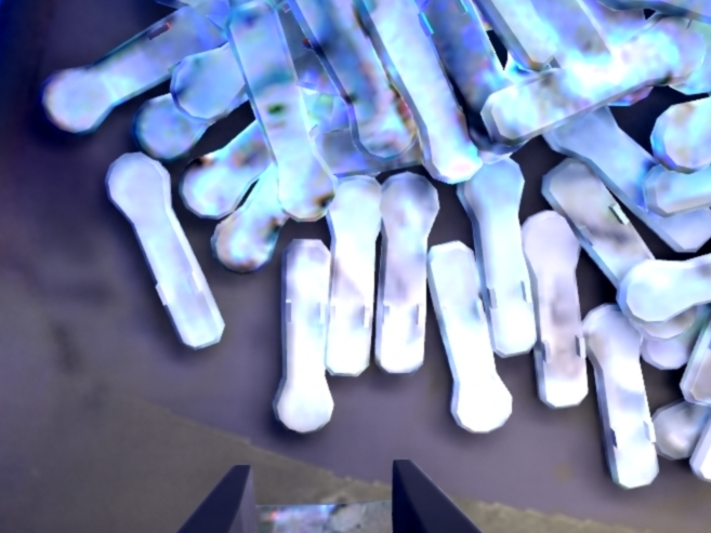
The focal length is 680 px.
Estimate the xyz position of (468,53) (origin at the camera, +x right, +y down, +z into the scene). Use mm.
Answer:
(19, -37, 121)

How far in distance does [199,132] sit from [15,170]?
0.037 m

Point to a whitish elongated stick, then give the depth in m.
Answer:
(306, 352), 0.136 m

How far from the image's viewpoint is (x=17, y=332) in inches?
5.29

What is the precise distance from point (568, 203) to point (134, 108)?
0.083 m

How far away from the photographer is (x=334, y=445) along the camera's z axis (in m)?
0.145

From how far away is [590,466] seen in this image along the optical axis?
0.150 metres

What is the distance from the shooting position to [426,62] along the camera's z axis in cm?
12.1

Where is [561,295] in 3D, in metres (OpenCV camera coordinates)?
(0.039, 0.006, 0.136)

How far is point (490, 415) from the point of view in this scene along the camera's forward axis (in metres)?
0.142

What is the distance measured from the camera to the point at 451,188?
0.134m

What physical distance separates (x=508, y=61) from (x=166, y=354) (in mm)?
86

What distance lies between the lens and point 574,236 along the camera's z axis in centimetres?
13.4

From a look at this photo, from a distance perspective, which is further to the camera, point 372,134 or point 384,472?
point 384,472

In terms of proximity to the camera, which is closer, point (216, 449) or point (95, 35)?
point (95, 35)

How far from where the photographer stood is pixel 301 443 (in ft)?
0.473
